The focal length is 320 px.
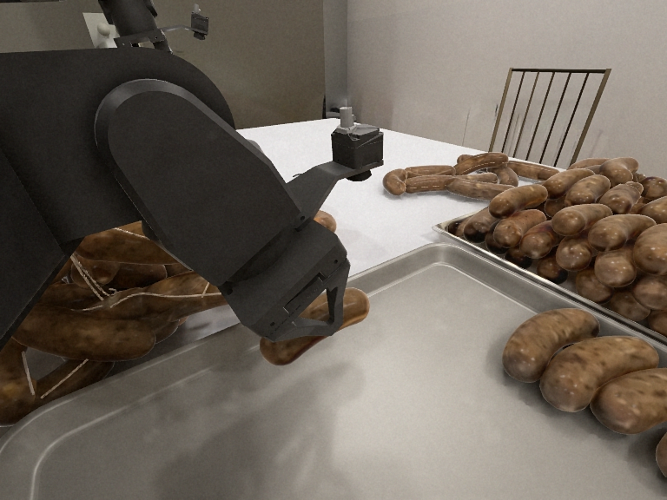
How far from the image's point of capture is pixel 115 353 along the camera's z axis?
25.5 centimetres

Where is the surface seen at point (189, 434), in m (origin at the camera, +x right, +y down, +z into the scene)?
(-0.104, 0.134, 0.234)

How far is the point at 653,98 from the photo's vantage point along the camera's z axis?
4.212 ft

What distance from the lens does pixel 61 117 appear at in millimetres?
100

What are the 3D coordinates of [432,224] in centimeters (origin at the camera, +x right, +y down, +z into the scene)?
(16.1, -4.2, 52.3)

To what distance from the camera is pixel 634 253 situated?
12.32 inches

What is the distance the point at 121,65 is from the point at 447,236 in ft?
1.34

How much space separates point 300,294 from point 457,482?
158 mm

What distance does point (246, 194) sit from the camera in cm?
13.8

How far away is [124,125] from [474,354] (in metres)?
0.30

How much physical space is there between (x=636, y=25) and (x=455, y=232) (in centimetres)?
156.0

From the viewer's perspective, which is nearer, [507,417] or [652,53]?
[507,417]

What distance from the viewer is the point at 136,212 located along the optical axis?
124mm

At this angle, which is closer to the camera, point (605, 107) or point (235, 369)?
point (235, 369)

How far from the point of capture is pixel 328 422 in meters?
0.24

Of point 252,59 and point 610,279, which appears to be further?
point 252,59

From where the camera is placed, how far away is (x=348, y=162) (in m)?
0.20
